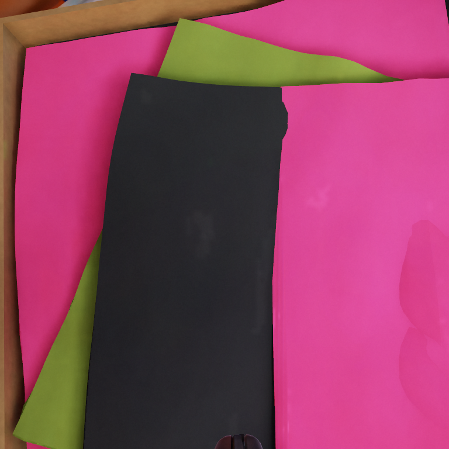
Only counting the approach direction, the spot at pixel column 38, row 188 is forward of the fingertip plane by 5.3 inches.
To line the gripper up with the spot at pixel column 38, row 188, it needs to move 3.3 inches left.
The off-center distance of the spot at pixel column 445, row 114 from the gripper centerline is 2.9 inches right.
The spot at pixel column 72, row 110 is located 6.8 inches from the end effector's fingertips.
Looking down the gripper's axis, the fingertips are behind the spot at pixel column 445, row 114 by 4.7 inches.
As shown by the wrist cam, the gripper reaches the spot at pixel column 445, row 114 in aim by moving up.
